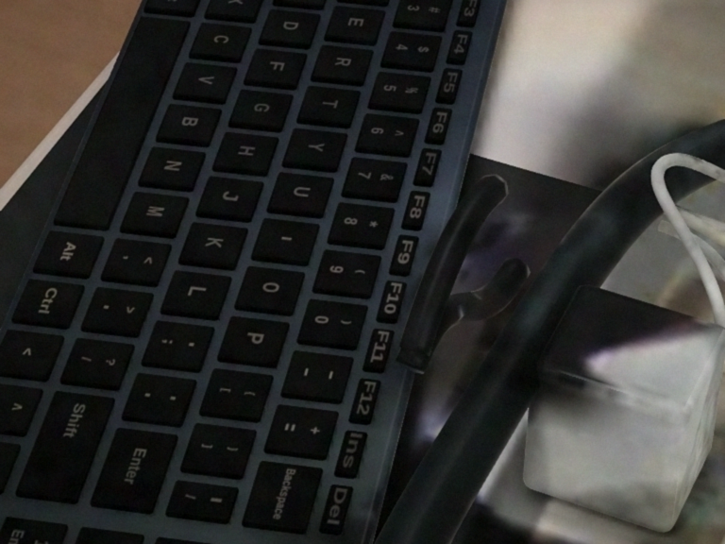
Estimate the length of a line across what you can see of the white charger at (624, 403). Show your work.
Physical size ≈ 5.2 cm
Endpoints: (592, 509), (654, 305)
Size in pixels = sqrt((654 - 592)^2 + (509 - 305)^2) = 213 px
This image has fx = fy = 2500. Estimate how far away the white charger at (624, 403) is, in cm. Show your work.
Distance = focal length * physical size / size in pixels = 2500 * 5.2 / 213 = 61.0 cm
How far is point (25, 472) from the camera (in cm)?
59.3
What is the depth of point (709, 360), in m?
0.586
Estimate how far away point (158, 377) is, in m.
0.616
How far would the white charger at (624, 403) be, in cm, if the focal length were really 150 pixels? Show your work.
Distance = focal length * physical size / size in pixels = 150 * 5.2 / 213 = 3.7 cm
